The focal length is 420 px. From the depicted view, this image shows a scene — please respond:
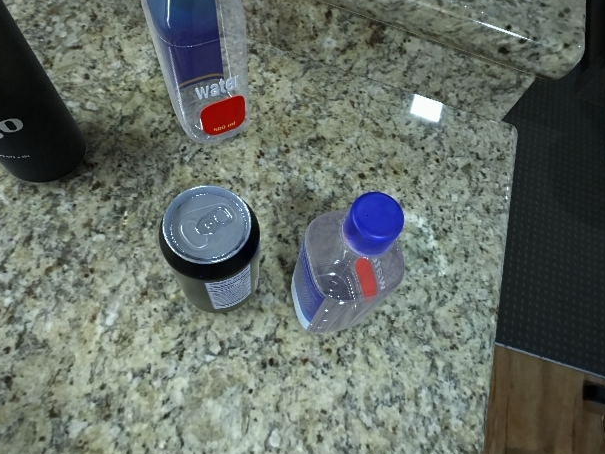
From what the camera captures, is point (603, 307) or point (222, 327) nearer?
point (222, 327)

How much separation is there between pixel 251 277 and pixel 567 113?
1.959 meters

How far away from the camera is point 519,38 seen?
0.395m

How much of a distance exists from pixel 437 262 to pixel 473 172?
0.122 m

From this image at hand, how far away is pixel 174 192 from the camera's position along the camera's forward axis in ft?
1.362

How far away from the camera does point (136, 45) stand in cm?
48.4

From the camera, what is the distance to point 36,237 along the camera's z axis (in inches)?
15.10

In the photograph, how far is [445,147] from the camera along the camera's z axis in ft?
1.554

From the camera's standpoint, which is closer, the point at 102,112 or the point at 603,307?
the point at 102,112

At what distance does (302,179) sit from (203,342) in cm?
18.5

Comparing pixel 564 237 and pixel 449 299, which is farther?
pixel 564 237

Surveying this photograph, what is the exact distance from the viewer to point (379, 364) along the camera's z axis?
36.7 centimetres

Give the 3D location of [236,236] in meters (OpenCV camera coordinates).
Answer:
(-0.042, 0.006, 0.275)

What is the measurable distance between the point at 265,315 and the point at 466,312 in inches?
7.54

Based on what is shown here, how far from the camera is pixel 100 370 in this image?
1.128 feet

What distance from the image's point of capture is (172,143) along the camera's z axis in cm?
43.7

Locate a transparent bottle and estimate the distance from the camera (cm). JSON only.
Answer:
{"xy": [210, 38], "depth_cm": 28.7}

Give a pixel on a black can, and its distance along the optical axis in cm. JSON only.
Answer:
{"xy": [206, 261], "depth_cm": 26.1}

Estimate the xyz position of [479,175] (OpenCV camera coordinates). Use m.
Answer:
(0.198, -0.057, 0.463)
